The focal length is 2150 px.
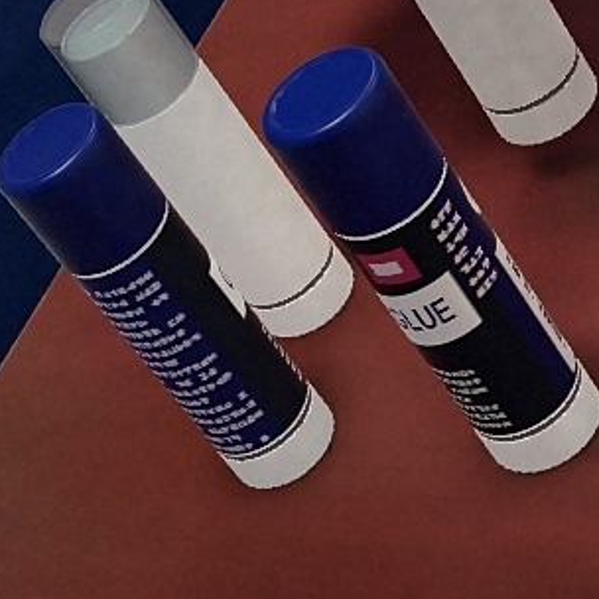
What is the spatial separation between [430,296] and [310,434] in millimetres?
74

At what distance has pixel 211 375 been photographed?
44.3 centimetres

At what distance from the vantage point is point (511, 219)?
487mm

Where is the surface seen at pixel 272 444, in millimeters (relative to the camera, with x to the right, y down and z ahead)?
(-6, 31, 456)

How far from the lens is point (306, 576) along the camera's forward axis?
44.1cm

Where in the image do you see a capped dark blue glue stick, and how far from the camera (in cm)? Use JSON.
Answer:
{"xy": [172, 268], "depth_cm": 42.9}

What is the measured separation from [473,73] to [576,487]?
0.333ft

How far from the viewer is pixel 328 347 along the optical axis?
489 millimetres

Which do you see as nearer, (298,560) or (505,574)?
(505,574)

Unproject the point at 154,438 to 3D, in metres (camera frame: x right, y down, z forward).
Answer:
(-0.034, 0.032, 0.499)

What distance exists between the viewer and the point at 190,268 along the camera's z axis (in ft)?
1.417

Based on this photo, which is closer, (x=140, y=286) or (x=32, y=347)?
(x=140, y=286)

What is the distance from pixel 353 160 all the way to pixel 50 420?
175 mm

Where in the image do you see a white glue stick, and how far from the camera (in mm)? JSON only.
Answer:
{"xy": [505, 30], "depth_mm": 460}

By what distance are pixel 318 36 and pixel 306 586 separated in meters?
0.197

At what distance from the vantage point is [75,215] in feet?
1.361

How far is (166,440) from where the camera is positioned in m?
0.497

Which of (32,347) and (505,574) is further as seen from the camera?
(32,347)

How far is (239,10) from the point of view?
2.031ft
